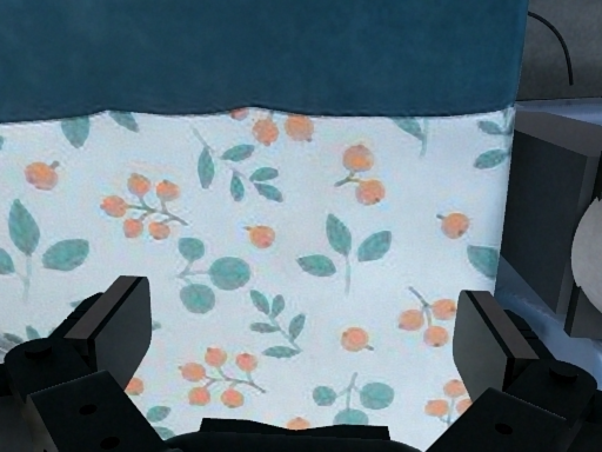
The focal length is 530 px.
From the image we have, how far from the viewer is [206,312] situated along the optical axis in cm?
47.8

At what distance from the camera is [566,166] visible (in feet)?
1.515

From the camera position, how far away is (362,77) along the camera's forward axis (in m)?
0.413

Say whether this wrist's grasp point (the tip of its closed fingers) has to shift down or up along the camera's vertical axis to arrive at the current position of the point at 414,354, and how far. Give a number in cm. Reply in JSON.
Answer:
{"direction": "down", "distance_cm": 9.4}

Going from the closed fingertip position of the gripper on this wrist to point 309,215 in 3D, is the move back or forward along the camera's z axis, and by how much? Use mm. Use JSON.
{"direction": "forward", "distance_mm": 293}

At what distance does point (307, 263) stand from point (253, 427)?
37.3 cm

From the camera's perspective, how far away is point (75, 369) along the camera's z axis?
0.322 feet

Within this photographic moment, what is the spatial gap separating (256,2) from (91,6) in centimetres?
12.7

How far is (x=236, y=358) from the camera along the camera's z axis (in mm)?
491

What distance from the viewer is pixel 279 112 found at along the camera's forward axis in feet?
1.386

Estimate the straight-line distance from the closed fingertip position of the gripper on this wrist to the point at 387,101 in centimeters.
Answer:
29.8

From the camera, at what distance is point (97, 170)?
0.442 metres

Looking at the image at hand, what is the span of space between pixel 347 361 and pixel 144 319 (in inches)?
14.50

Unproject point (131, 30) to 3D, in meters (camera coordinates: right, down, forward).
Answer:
(-0.131, -0.150, 0.408)

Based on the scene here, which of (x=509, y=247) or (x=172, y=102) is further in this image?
(x=509, y=247)

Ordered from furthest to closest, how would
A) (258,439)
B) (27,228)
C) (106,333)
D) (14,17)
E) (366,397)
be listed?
(366,397), (27,228), (14,17), (106,333), (258,439)

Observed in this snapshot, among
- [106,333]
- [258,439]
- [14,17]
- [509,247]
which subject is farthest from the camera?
[509,247]

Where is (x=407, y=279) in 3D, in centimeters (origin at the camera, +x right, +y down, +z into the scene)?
(9.2, 4.6, 46.1)

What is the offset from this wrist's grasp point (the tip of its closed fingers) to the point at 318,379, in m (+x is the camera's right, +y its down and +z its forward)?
(0.015, 0.120, 0.341)

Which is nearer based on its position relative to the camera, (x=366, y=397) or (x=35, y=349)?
(x=35, y=349)

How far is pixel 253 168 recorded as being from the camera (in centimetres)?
43.7

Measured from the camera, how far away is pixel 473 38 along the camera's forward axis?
0.401 m

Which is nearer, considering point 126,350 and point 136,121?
point 126,350

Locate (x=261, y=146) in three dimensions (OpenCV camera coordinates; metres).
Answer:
(-0.032, -0.064, 0.431)

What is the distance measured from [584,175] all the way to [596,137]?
0.152 meters

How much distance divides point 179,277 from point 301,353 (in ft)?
0.429

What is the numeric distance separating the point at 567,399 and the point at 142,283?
0.102 metres
